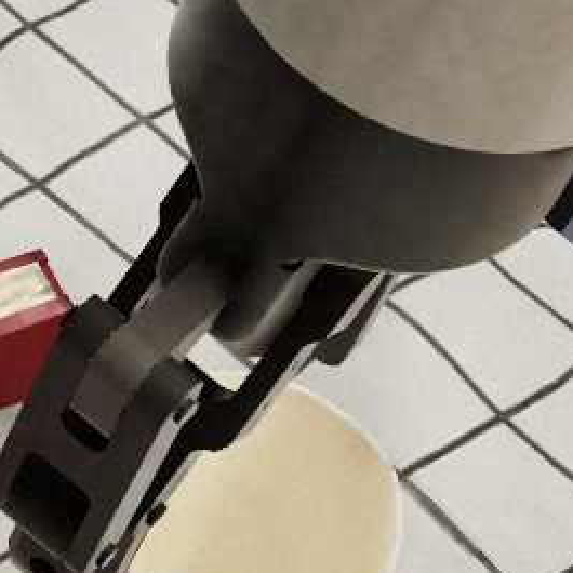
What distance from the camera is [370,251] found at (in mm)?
766

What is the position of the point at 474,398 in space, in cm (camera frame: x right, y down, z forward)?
(4.8, 2.9, 115.7)

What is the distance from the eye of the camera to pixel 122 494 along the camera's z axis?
2.569 feet

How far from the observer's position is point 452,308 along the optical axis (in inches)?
46.29

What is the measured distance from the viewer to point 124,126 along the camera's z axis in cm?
122.3

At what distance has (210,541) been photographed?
1.08 metres

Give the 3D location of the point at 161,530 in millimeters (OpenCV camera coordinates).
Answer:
(-30, 58, 1069)

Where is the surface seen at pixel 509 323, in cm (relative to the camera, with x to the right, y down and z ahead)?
(5.8, 1.0, 117.9)

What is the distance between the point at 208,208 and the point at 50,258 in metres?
0.41

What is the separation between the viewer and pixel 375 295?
886mm

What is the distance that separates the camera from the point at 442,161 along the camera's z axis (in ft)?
2.44

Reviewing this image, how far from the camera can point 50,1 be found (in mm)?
1257

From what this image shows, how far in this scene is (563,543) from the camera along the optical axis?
1.13 metres
